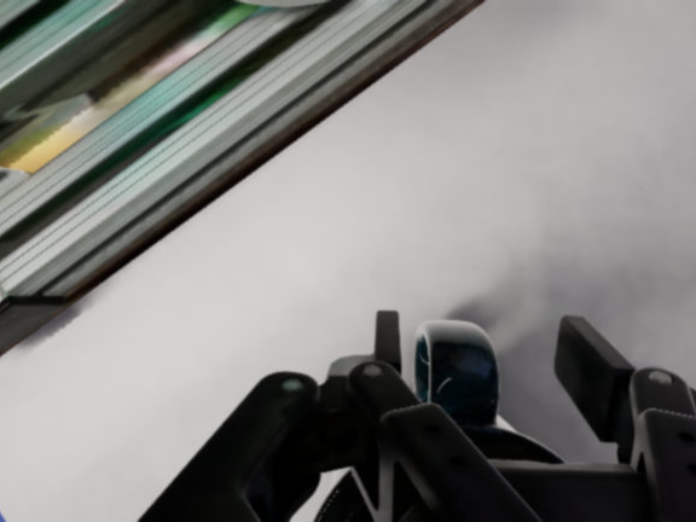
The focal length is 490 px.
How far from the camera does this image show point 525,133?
251mm

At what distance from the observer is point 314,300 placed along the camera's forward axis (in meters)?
0.250

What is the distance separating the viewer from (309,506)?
0.243m

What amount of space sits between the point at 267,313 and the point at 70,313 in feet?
0.324

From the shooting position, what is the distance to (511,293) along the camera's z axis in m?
0.245

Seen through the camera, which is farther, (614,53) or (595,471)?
(614,53)

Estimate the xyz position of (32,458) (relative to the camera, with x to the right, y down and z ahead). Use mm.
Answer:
(-155, 97, 252)

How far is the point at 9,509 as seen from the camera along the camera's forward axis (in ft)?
0.824

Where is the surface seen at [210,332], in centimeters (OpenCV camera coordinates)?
(-6.9, 3.6, 25.2)

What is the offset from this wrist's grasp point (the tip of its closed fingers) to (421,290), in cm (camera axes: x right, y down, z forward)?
(-0.5, -1.1, 8.6)

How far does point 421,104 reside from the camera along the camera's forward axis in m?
0.255

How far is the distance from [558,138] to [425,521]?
226 mm

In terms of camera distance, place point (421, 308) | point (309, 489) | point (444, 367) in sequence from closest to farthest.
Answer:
1. point (309, 489)
2. point (444, 367)
3. point (421, 308)

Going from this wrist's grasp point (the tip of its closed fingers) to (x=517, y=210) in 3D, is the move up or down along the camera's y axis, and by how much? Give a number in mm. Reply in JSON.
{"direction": "up", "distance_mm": 52}

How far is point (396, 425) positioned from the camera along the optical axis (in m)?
0.088

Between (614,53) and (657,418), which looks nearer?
(657,418)

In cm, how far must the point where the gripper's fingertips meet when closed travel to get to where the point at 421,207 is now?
10.4

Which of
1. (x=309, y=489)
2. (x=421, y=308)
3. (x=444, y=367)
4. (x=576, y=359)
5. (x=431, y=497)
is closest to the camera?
(x=431, y=497)

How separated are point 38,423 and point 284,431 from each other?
215mm

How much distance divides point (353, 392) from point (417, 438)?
2.8cm

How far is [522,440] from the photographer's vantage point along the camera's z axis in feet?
0.495

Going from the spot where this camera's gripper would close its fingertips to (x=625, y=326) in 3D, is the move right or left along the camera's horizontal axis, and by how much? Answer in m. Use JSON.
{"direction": "right", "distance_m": 0.100}

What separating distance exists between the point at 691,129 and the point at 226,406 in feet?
0.927

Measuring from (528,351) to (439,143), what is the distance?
117 mm

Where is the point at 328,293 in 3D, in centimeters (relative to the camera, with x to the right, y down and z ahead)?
(-1.0, 1.6, 25.0)

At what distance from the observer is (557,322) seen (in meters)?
0.243
